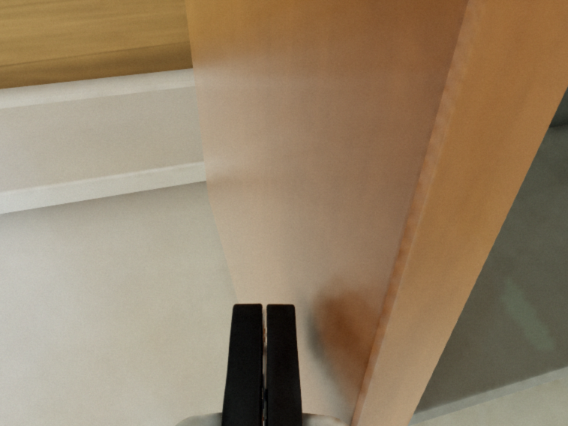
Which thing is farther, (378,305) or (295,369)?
(295,369)

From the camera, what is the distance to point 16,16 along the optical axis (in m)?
0.454

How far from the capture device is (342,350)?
9.2 centimetres

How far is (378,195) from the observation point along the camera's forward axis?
0.206ft

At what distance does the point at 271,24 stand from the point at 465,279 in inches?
2.45

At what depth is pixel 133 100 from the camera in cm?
51.0

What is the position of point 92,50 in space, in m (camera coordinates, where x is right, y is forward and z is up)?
(-0.206, 0.497, 0.175)

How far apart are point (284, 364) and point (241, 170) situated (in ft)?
0.273

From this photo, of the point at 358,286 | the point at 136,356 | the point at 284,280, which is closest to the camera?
the point at 358,286

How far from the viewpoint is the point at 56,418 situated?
0.276 m

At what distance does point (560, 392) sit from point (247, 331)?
11.15 inches

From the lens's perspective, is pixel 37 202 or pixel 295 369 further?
pixel 37 202

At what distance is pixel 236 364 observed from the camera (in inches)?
3.92

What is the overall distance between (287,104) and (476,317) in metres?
0.164

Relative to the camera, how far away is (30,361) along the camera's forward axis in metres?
0.302

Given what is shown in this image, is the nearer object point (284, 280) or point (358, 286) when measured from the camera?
point (358, 286)

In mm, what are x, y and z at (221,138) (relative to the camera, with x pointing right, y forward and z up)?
(-27, 203, 32)

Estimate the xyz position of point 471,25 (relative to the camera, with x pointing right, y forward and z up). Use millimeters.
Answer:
(16, 41, 16)

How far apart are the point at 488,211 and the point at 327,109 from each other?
2.8cm

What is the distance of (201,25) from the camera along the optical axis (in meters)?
0.197

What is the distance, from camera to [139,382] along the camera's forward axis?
0.295m

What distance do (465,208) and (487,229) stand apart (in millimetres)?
12

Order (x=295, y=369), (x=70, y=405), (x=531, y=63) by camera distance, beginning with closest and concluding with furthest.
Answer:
(x=531, y=63) < (x=295, y=369) < (x=70, y=405)
